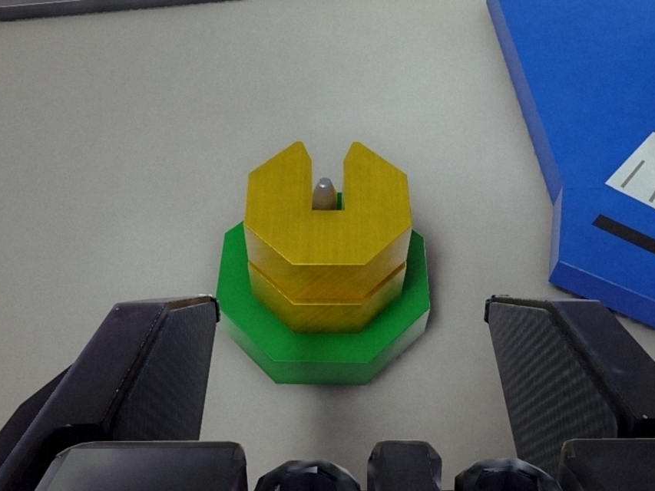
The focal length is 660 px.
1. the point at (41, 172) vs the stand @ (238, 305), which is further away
point at (41, 172)
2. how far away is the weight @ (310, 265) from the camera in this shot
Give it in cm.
13.5
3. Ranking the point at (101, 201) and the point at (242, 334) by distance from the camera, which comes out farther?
point at (101, 201)
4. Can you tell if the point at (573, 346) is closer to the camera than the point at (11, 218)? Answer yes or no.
yes
